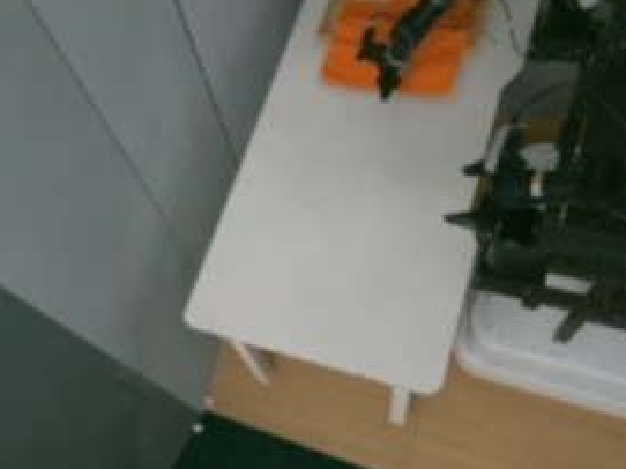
Query: So how far away from us is pixel <396, 185> in this picture? In meters, please.
Result: 1.54 m
Query: Give me the range from the camera to pixel <116, 174>. In meters, please.
Result: 1.24 m
Query: How much more distant from the viewpoint is pixel <428, 243> than pixel <28, 273>? In meters, please.
Result: 0.49 m
Query: how far away is pixel <282, 273> from pixel <28, 273>
In meters, please.
Result: 0.64 m
Query: what's the real distance pixel <428, 243> to pixel <396, 185>
In meters, please.
Result: 0.17 m
Query: What's the range from the camera to pixel <153, 350>? In meters, please.
Result: 1.55 m
Query: How far does the camera sit from pixel <128, 308>? In meters, please.
Result: 1.37 m
Query: Is pixel <282, 273> in excess of 2.9 m from the lens? Yes or no?
Result: no
